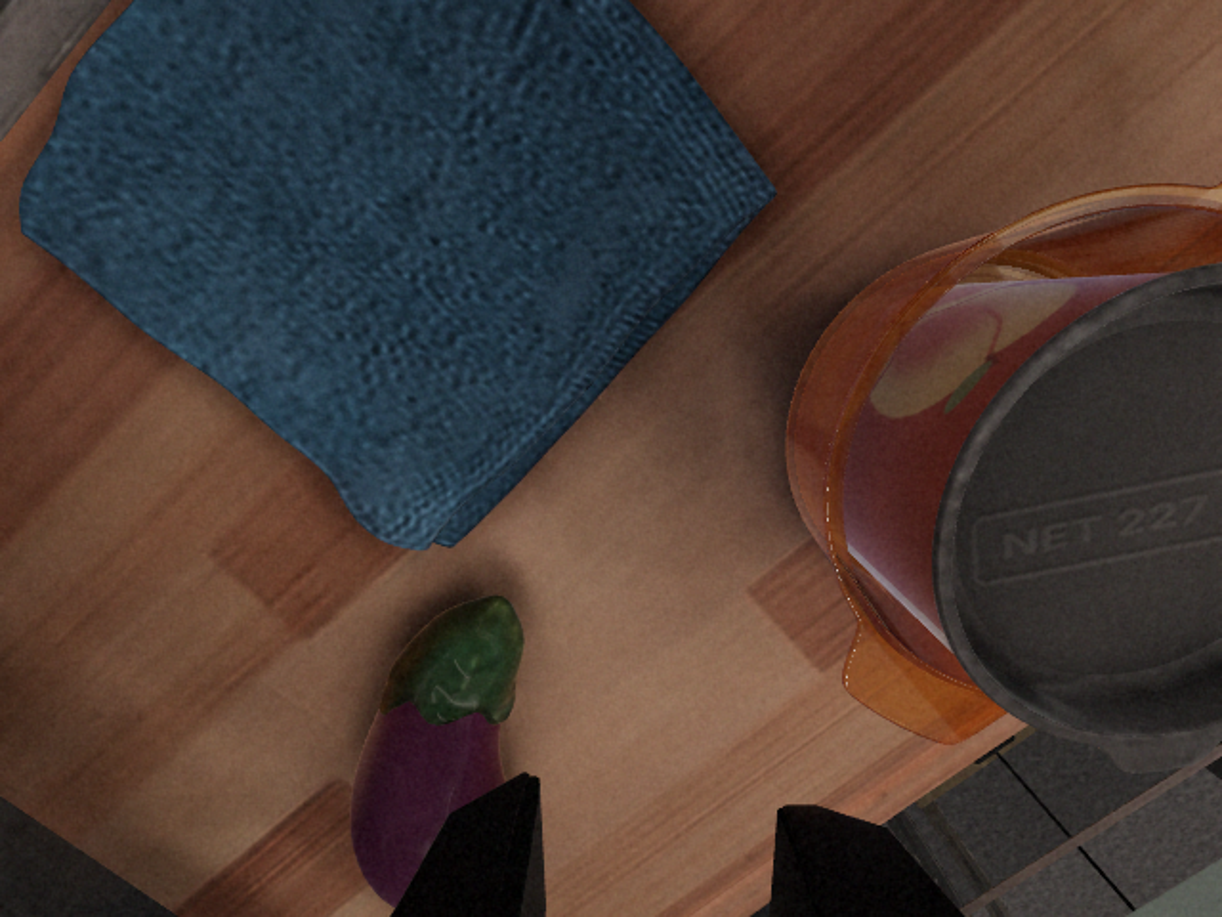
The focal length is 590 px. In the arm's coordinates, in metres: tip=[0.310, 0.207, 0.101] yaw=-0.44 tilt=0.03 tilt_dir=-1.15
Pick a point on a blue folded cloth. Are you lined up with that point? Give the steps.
Blue folded cloth: pixel (306, 182)
Spot straight below the gripper: (628, 605)
Offset right in the image ≈ -0.061 m
Offset up in the image ≈ 0.090 m
Image right, in the arm's axes = (cos(yaw), sin(yaw)) = (cos(-0.44), sin(-0.44)) = (0.905, -0.426)
Image up, in the arm's axes = (-sin(yaw), cos(yaw)) = (0.426, 0.905)
Move = offset right · image right + offset up · image up = -0.061 · (0.905, -0.426) + 0.090 · (0.426, 0.905) = (-0.017, 0.107) m
New position = tip + move = (0.310, 0.207) + (-0.017, 0.107) = (0.293, 0.314) m
Length of the move = √((-0.017)² + 0.107²) = 0.108 m
Lined up (within 0.02 m)? 0.108 ≥ 0.02, so no
